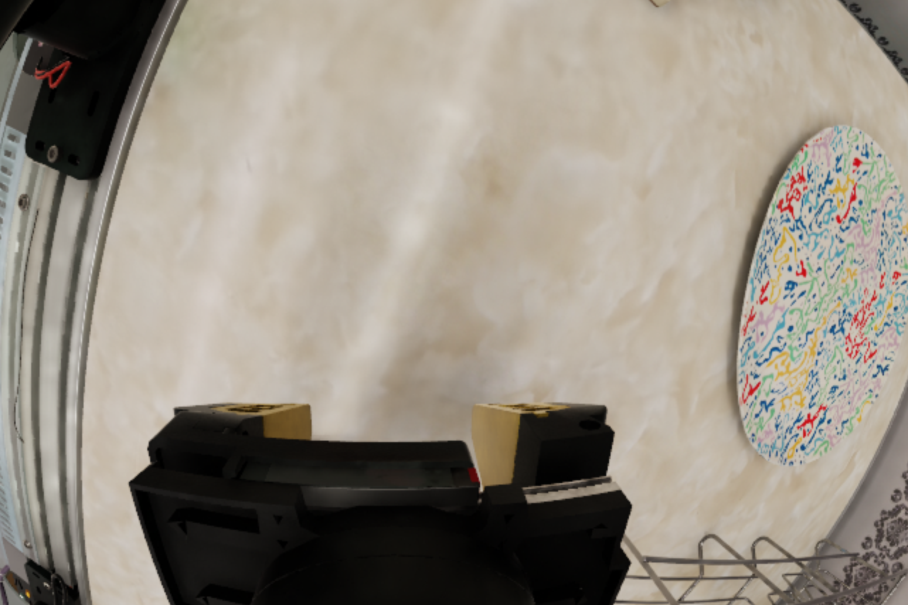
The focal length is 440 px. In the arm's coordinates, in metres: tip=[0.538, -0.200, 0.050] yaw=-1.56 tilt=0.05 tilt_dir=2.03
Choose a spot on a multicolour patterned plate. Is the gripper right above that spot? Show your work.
Multicolour patterned plate: pixel (813, 240)
Spot straight below the gripper: (396, 372)
Offset right in the picture ≈ 0.277 m
Offset up in the picture ≈ 0.074 m
Picture right, in the arm's axes = (cos(yaw), sin(yaw)) = (cos(-1.56), sin(-1.56)) = (0.011, -1.000)
Picture up, in the arm's axes = (-sin(yaw), cos(yaw)) = (1.000, 0.011)
Move = offset right · picture right + offset up · picture up = 0.277 · (0.011, -1.000) + 0.074 · (1.000, 0.011) = (0.077, -0.276) m
Goal = tip + move = (0.538, -0.200) + (0.077, -0.276) = (0.615, -0.476) m
Length of the move = √(0.077² + (-0.276)²) = 0.287 m
Lined up (within 0.02 m)? 0.287 ≥ 0.02, so no
